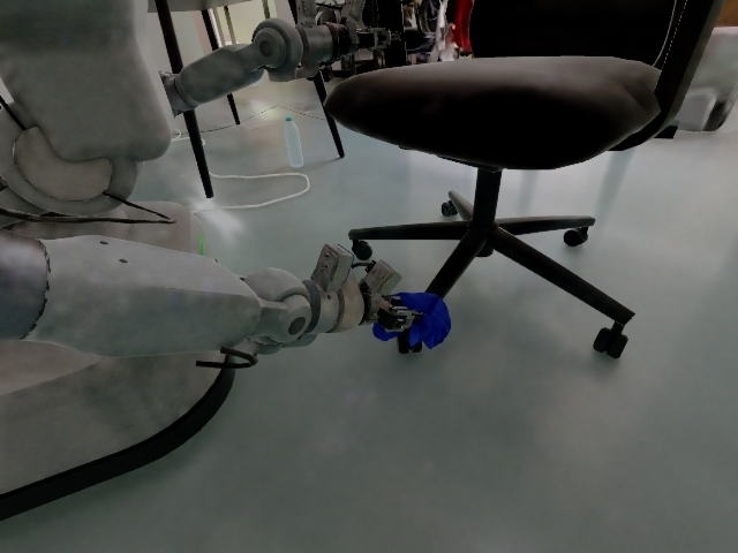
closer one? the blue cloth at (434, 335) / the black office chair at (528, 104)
black office chair

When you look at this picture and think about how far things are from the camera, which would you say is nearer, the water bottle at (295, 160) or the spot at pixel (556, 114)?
spot at pixel (556, 114)

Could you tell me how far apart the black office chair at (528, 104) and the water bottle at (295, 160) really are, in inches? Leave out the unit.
57

